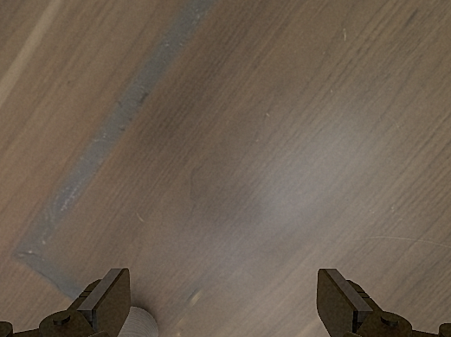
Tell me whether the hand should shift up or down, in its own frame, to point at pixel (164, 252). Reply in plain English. To aim directly at pixel (164, 252), the end effector must shift, in its own frame, down.
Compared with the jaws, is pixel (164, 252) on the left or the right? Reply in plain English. left
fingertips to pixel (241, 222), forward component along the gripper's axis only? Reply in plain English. About 4.9 inches.
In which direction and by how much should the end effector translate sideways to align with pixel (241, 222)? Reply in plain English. For pixel (241, 222): 0.7 inches right.
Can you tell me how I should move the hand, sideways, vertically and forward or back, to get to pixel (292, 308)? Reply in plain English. Head 2.5 inches right, 3.3 inches down and 4.8 inches forward.
